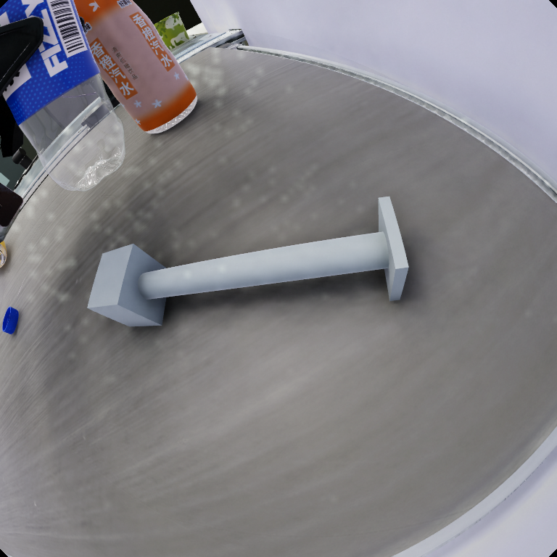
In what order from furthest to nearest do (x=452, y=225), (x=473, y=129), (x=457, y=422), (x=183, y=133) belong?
(x=183, y=133)
(x=473, y=129)
(x=452, y=225)
(x=457, y=422)

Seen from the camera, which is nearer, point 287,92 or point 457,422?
point 457,422

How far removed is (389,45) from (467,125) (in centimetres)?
14.3

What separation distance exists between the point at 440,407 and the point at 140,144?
32.6 cm

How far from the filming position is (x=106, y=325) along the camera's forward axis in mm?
138

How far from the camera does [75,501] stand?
9.2 centimetres

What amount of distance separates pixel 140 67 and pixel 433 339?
0.282m

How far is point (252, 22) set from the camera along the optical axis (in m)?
0.353

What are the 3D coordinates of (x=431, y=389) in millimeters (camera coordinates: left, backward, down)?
(-53, -77, 38)

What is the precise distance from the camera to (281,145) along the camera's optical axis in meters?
0.154

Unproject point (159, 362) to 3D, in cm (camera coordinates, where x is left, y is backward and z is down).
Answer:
(5.7, -11.5, 4.1)

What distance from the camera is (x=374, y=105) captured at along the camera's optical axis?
5.81 inches

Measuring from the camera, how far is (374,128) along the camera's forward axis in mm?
137

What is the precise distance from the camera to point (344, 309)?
0.099 metres

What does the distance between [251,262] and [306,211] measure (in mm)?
46

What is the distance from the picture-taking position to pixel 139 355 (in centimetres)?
12.1

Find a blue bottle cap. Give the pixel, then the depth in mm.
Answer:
(10, 320), 187 mm
